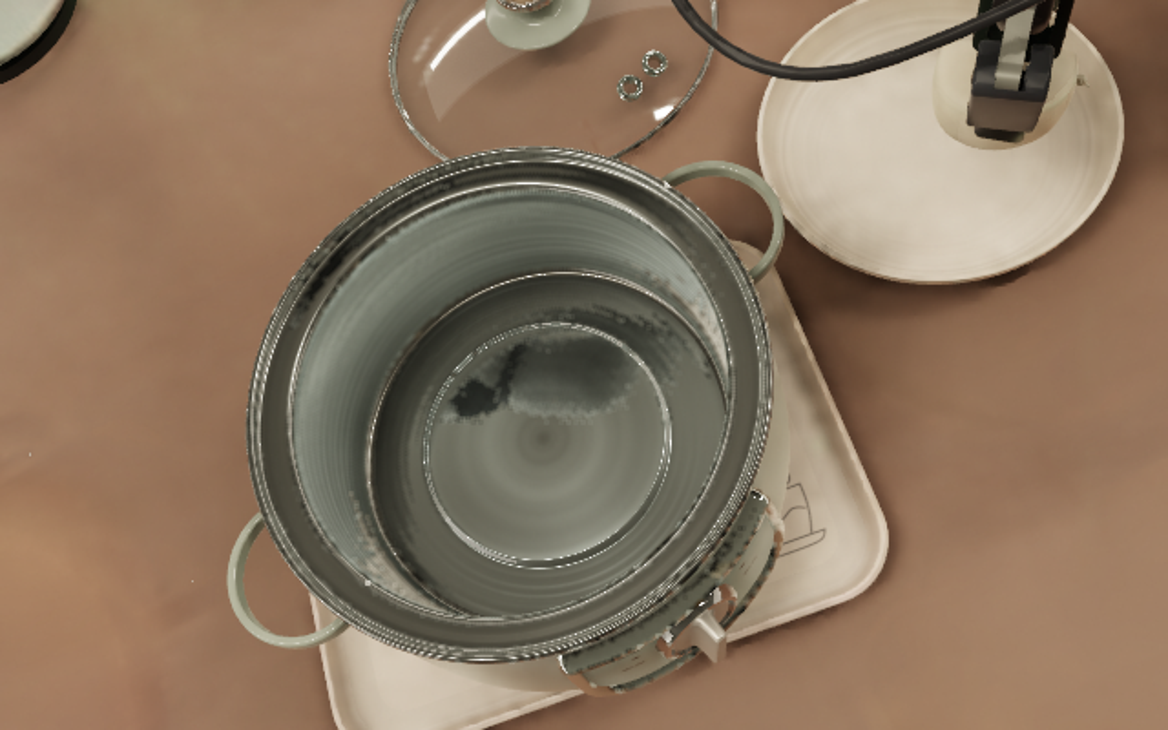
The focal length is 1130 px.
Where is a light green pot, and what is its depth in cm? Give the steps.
Position in the image: (601, 493)
Edge pixels: (248, 393), (789, 440)
Size in pixels = sqrt((789 - 248)^2 + (440 - 393)^2) = 543 px
True size: about 25.2 cm
Distance from the camera = focal length * true size / size in pixels = 1130 * 25.2 / 543 = 52.4 cm
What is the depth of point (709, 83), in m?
0.718
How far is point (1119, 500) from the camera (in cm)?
56.9
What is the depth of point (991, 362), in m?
0.610
